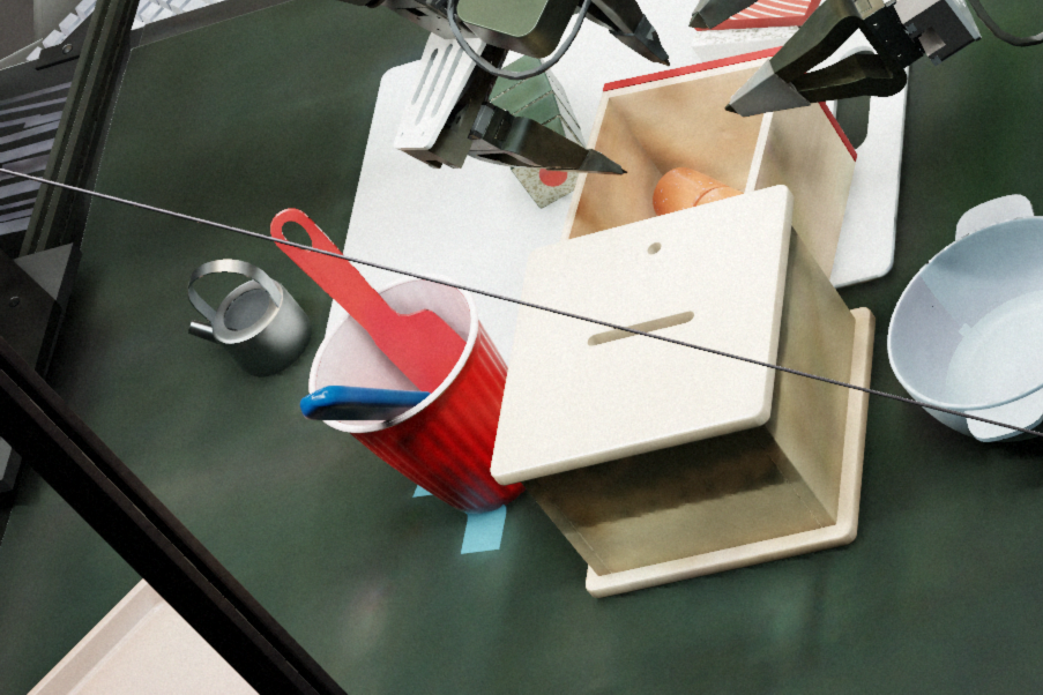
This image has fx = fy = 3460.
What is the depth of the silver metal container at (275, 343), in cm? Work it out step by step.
Physical size: about 7.9 cm
Opposite edges: (190, 277), (302, 354)
Size in pixels = sqrt((302 - 190)^2 + (354 - 277)^2) = 136 px
Depth = focal length * physical size / size in pixels = 3460 * 7.9 / 136 = 201.0 cm
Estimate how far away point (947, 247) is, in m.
1.733
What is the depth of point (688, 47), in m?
2.010
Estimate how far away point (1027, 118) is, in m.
1.850
